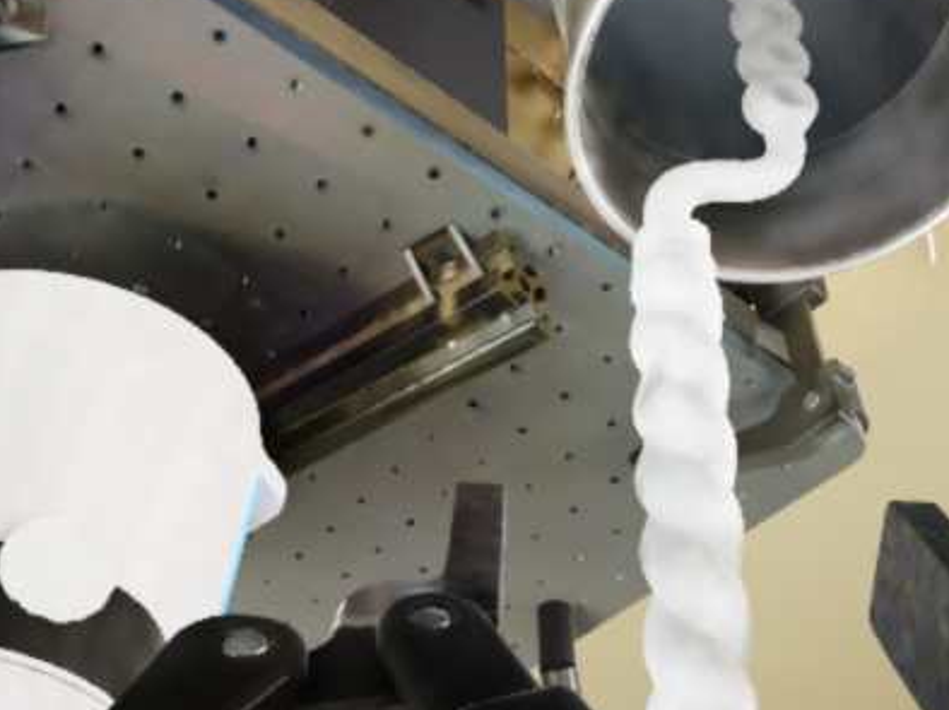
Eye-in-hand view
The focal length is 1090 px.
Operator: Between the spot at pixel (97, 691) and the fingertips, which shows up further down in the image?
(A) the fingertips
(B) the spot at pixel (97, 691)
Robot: (B)
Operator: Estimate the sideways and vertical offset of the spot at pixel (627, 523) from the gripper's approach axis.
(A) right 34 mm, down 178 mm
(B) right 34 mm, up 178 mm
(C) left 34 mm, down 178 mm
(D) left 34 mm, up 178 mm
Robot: (A)
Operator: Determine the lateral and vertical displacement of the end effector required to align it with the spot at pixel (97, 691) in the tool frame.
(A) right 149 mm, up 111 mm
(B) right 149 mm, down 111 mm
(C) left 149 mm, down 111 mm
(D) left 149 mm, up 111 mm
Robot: (C)
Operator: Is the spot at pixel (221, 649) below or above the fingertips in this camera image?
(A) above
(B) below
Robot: (B)
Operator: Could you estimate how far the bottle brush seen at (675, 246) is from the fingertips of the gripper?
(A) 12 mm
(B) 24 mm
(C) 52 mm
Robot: (C)
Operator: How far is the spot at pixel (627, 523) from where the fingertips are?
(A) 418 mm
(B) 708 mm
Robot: (A)
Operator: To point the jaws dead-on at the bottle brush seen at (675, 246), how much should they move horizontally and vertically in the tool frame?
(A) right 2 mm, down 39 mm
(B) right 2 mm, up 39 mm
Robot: (B)
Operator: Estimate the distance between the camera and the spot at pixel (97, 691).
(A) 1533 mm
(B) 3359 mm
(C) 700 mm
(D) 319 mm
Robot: (D)
